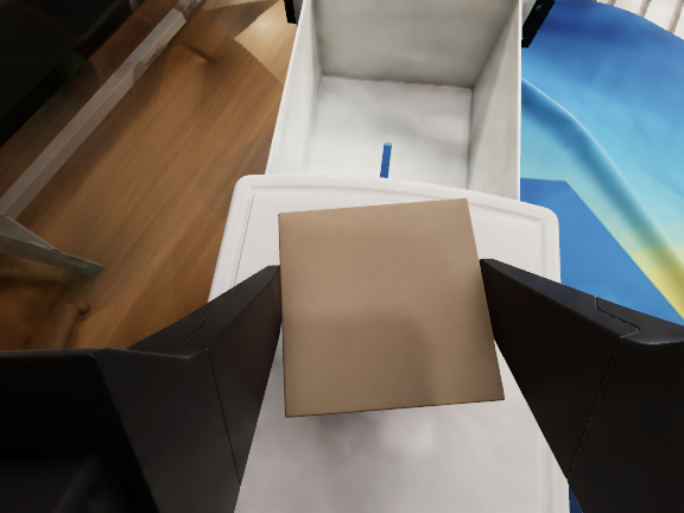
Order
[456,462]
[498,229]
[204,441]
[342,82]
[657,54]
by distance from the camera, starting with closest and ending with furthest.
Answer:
[204,441] < [456,462] < [498,229] < [342,82] < [657,54]

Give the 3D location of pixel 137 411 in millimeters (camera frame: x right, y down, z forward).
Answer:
(-25, 19, 43)

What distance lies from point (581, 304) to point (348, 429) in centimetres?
11.5

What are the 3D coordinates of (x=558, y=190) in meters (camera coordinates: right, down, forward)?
(0.242, -0.074, 0.407)

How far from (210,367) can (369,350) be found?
0.049 metres

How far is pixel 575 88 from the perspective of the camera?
1.454 ft

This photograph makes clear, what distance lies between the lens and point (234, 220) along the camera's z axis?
0.610 feet

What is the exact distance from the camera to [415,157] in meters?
0.302

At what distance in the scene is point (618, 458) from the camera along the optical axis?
0.208 ft

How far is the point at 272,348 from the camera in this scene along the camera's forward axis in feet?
0.316

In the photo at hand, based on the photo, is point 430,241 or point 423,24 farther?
point 423,24

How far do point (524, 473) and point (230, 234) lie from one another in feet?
0.559

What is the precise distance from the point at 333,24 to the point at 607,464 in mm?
307

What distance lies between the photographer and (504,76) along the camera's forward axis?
0.811 ft

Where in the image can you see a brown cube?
(385, 336)

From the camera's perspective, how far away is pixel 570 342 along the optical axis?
0.072 m

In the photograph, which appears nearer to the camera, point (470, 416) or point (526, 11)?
point (470, 416)

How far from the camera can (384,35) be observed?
0.921 feet
